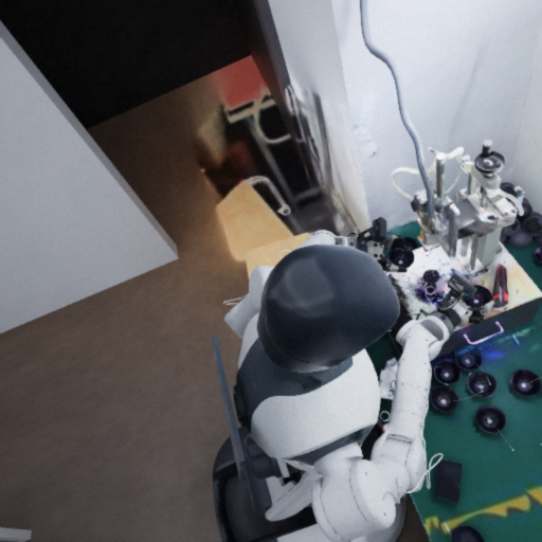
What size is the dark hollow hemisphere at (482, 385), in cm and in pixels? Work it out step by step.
Physical size ≈ 7.4 cm
Edge pixels: (482, 371), (482, 397)
Size in the image = 397 - 371 = 26 px
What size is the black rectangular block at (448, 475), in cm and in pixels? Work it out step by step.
Physical size ≈ 10.2 cm
Edge pixels: (446, 500), (450, 461)
Size in the image = sqrt((450 - 446)^2 + (500 - 461)^2) = 39 px
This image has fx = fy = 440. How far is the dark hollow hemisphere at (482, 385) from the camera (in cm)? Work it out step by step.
Depth = focal length * physical size / size in the image = 440 * 7.4 / 26 = 125.2 cm
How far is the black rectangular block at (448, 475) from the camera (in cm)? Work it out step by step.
Depth = focal length * physical size / size in the image = 440 * 10.2 / 39 = 115.1 cm
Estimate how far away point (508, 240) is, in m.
1.534
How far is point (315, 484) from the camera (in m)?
0.819
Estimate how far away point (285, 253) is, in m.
2.098
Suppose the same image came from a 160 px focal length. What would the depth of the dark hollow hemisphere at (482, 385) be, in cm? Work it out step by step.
Depth = focal length * physical size / size in the image = 160 * 7.4 / 26 = 45.5 cm
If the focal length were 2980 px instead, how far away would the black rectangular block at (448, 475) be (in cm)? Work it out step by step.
Depth = focal length * physical size / size in the image = 2980 * 10.2 / 39 = 779.4 cm
